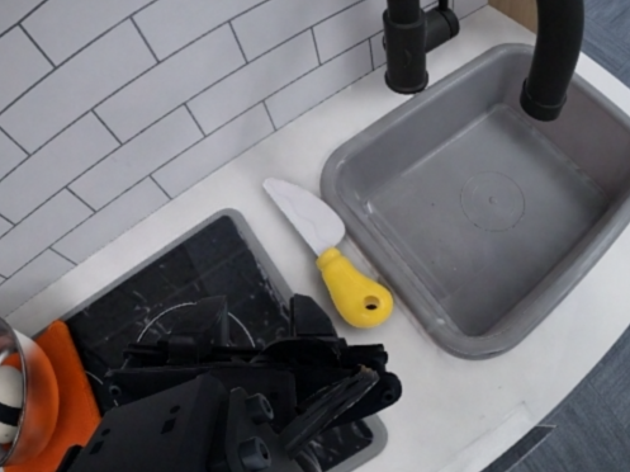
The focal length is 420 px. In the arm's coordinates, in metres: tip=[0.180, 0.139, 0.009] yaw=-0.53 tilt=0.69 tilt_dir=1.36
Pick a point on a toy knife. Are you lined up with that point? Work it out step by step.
Toy knife: at (317, 230)
Spot straight below the gripper: (287, 340)
Gap right in the image ≈ 0.021 m
Gap up in the image ≈ 0.070 m
Image right, in the arm's axes = (cos(yaw), sin(yaw)) = (cos(-0.53), sin(-0.53)) = (0.863, -0.506)
Image up, in the arm's axes = (-sin(yaw), cos(yaw)) = (0.506, 0.863)
Move = gap right × image right + gap up × image up = 0.021 × (0.863, -0.506) + 0.070 × (0.506, 0.863) = (0.054, 0.050) m
New position = tip + move = (0.180, 0.139) + (0.054, 0.050) = (0.234, 0.189) m
Distance to move = √(0.054² + 0.050²) = 0.074 m
Lined up (within 0.02 m)? 0.074 ≥ 0.02, so no
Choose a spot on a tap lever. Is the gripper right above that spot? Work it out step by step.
Tap lever: at (454, 24)
Spot straight below the gripper: (287, 340)
Gap right in the image ≈ 0.145 m
Gap up in the image ≈ 0.210 m
Image right, in the arm's axes = (cos(yaw), sin(yaw)) = (cos(-0.53), sin(-0.53)) = (0.863, -0.506)
Image up, in the arm's axes = (-sin(yaw), cos(yaw)) = (0.506, 0.863)
Move = gap right × image right + gap up × image up = 0.145 × (0.863, -0.506) + 0.210 × (0.506, 0.863) = (0.231, 0.108) m
New position = tip + move = (0.180, 0.139) + (0.231, 0.108) = (0.411, 0.247) m
Distance to move = √(0.231² + 0.108²) = 0.255 m
Lined up (within 0.02 m)? 0.255 ≥ 0.02, so no
